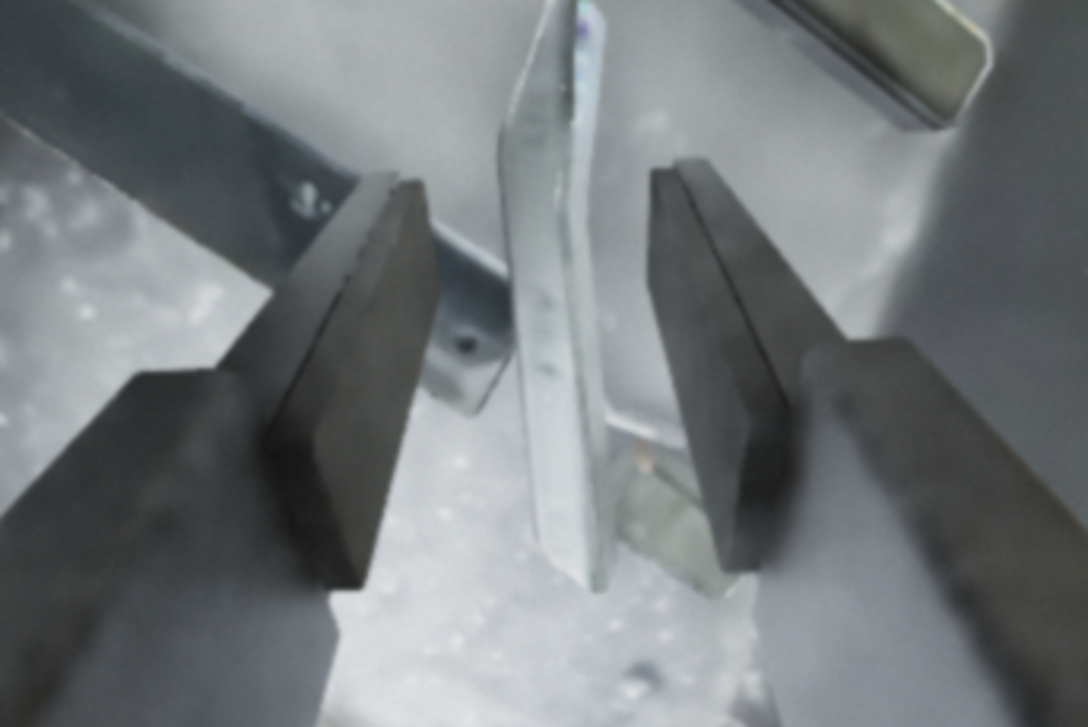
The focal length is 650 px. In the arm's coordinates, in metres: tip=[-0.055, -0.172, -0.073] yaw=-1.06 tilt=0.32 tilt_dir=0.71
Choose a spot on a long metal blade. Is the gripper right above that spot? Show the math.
Long metal blade: pixel (531, 188)
Where the gripper would land: (544, 227)
Gap right in the picture: about -0.002 m
Gap up in the picture: about 0.005 m
Picture right, in the arm's axes = (cos(yaw), sin(yaw)) = (cos(-1.06), sin(-1.06)) = (0.489, -0.872)
Picture up, in the arm's axes = (-sin(yaw), cos(yaw)) = (0.872, 0.489)
Move = gap right * picture right + gap up * picture up = -0.002 * (0.489, -0.872) + 0.005 * (0.872, 0.489) = (0.003, 0.004) m
Goal = tip + move = (-0.055, -0.172) + (0.003, 0.004) = (-0.052, -0.168) m
Length of the move = sqrt(0.003^2 + 0.004^2) = 0.005 m
Lined up (within 0.02 m)? 0.005 < 0.02, so yes
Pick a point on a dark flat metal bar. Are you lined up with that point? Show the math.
Dark flat metal bar: pixel (125, 74)
Where the gripper would land: (544, 227)
Gap right in the picture: about -0.066 m
Gap up in the picture: about 0.025 m
Picture right, in the arm's axes = (cos(yaw), sin(yaw)) = (cos(-1.06), sin(-1.06)) = (0.489, -0.872)
Picture up, in the arm's axes = (-sin(yaw), cos(yaw)) = (0.872, 0.489)
Move = gap right * picture right + gap up * picture up = -0.066 * (0.489, -0.872) + 0.025 * (0.872, 0.489) = (-0.010, 0.070) m
Goal = tip + move = (-0.055, -0.172) + (-0.010, 0.070) = (-0.065, -0.102) m
Length of the move = sqrt((-0.010)^2 + 0.070^2) = 0.071 m
Lined up (within 0.02 m)? 0.071 >= 0.02, so no
